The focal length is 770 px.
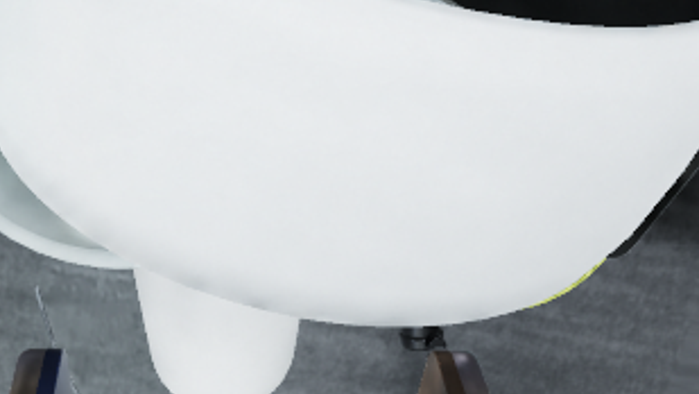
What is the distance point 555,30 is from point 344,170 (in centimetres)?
1.8

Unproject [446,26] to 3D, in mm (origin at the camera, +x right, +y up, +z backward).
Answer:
(6, 11, -56)

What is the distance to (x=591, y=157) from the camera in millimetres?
67

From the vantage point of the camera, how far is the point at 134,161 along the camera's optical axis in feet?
0.20

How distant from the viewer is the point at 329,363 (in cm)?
99.9

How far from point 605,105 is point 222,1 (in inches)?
1.18

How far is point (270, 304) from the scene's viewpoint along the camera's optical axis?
70mm

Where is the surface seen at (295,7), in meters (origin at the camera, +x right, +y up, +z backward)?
(-0.004, 0.013, -0.055)

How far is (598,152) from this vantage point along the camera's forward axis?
0.07 meters

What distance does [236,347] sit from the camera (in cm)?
14.2

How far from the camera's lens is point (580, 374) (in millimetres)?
1070

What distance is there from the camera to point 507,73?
0.193 feet

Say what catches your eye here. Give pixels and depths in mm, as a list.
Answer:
- hand controller (591, 1): 120 mm
